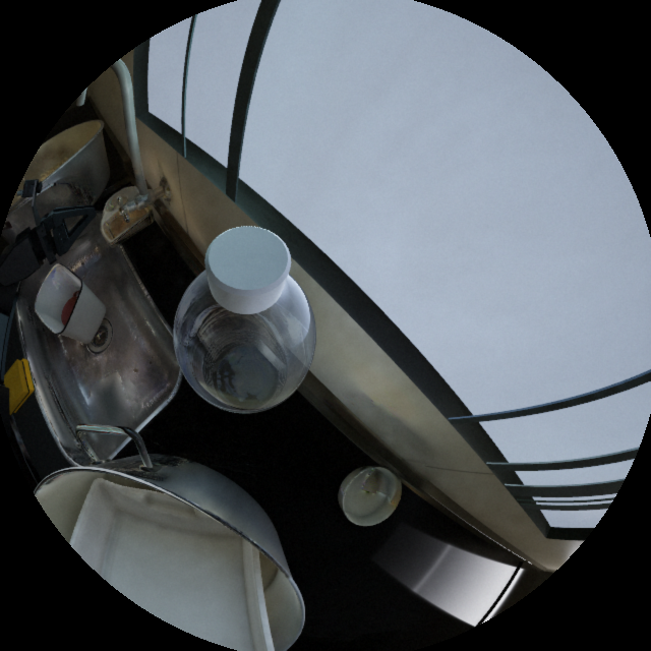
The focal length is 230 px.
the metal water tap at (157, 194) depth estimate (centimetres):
28.2
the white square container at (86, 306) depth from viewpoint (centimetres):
31.6
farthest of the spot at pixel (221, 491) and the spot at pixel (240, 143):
spot at pixel (221, 491)
